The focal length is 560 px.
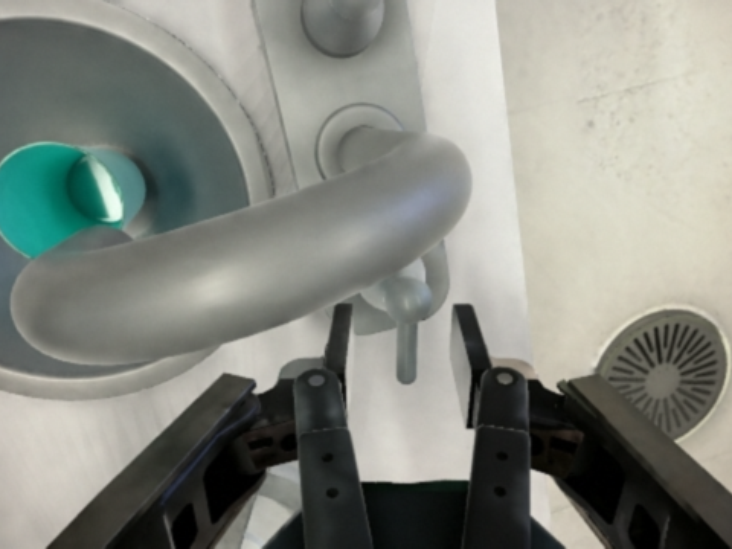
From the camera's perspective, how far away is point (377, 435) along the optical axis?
0.911ft

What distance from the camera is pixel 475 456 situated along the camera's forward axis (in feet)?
0.381

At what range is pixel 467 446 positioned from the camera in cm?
28.8

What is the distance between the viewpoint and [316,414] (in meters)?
0.133

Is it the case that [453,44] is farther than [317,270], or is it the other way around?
[453,44]

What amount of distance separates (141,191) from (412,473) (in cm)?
19.5

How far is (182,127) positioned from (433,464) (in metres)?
0.208

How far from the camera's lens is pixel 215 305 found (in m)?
0.079

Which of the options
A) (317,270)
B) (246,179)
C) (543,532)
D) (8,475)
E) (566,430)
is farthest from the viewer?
(8,475)

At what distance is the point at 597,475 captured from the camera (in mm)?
144

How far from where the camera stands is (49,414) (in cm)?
24.9

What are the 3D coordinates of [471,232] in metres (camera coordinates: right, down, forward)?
(0.049, -0.019, 0.258)

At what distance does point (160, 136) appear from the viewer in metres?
0.276

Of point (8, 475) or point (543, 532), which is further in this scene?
point (8, 475)

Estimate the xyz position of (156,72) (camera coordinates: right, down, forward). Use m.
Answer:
(-0.088, -0.085, 0.238)

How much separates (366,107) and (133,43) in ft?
0.299

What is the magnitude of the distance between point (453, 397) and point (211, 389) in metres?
0.166
